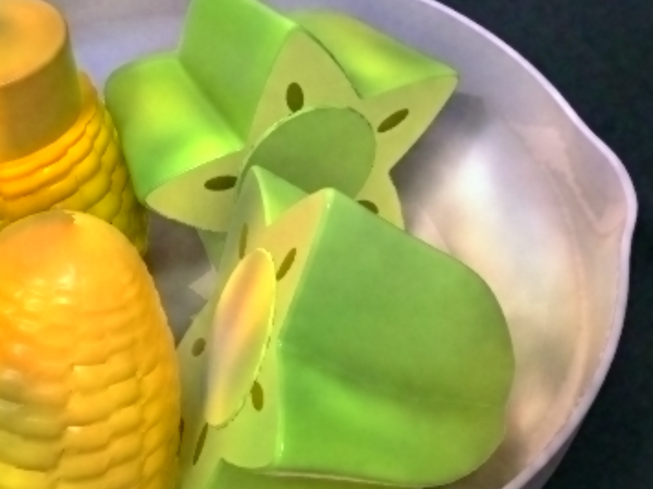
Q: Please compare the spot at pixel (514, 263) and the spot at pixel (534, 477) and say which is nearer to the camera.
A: The spot at pixel (534, 477).
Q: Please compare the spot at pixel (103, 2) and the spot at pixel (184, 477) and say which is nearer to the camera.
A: The spot at pixel (184, 477).
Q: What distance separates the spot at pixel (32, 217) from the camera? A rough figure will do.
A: 16 centimeters.
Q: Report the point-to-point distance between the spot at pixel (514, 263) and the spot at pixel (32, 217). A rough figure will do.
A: 8 centimeters.
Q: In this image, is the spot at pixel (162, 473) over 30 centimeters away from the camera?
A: No.
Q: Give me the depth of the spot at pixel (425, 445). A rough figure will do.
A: 17 centimeters.
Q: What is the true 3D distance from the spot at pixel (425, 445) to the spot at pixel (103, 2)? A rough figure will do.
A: 10 centimeters.
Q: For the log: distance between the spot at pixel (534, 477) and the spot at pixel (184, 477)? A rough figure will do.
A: 5 centimeters.
